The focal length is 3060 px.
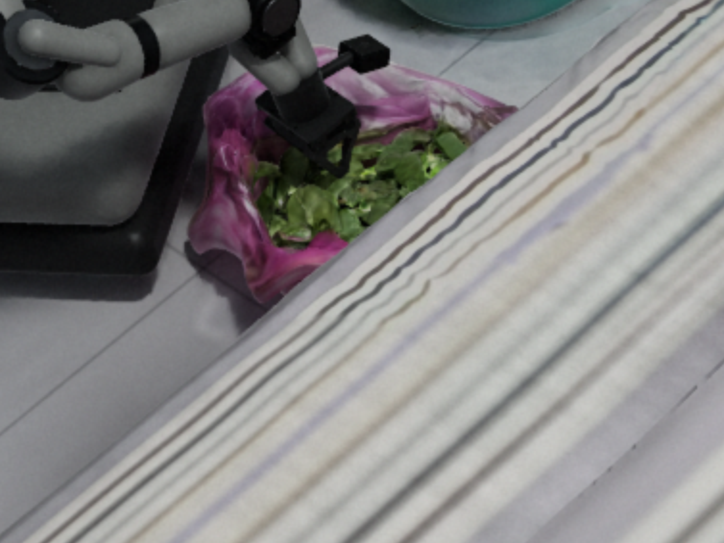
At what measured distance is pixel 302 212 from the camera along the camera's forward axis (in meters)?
3.283

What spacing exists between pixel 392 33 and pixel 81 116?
47.0cm

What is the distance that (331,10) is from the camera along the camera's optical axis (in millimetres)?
3685

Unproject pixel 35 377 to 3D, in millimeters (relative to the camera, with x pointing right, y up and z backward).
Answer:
(-358, -116, -3358)

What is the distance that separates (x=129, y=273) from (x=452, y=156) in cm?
37.5

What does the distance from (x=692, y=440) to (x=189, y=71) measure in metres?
1.137

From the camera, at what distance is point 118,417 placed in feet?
10.810

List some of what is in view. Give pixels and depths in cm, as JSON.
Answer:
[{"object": "green pod", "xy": [411, 162], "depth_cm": 333.7}]

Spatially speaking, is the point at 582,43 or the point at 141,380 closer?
the point at 141,380

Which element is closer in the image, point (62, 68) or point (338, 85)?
point (62, 68)

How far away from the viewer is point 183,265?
3434mm

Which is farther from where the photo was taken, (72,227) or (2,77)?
(72,227)

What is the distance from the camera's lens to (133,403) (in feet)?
10.840

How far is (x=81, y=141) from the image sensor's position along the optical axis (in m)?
3.307

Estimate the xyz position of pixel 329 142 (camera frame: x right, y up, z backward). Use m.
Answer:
(-0.035, 0.137, -3.251)

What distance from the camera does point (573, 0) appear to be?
3.608 m

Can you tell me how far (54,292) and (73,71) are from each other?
1.618ft

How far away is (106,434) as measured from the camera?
328.1cm
